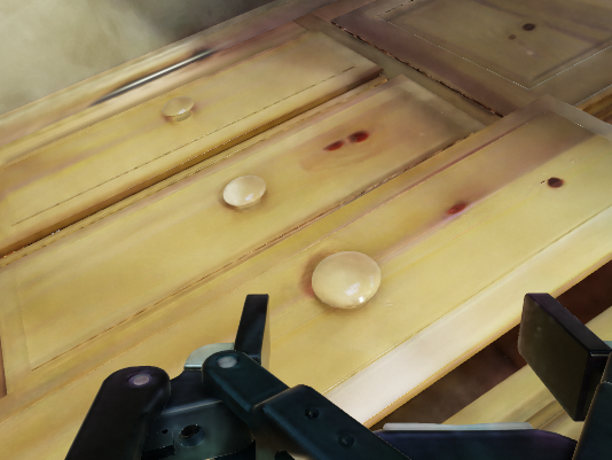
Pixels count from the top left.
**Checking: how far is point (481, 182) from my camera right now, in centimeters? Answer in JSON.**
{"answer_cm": 37.4}

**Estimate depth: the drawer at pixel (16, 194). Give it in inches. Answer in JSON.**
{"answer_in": 24.4}

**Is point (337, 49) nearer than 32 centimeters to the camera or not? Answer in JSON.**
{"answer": false}

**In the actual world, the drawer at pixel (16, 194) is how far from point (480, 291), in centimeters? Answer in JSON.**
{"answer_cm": 57.1}

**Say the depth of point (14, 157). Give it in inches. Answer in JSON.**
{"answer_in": 28.0}

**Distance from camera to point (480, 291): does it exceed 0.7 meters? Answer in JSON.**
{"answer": false}

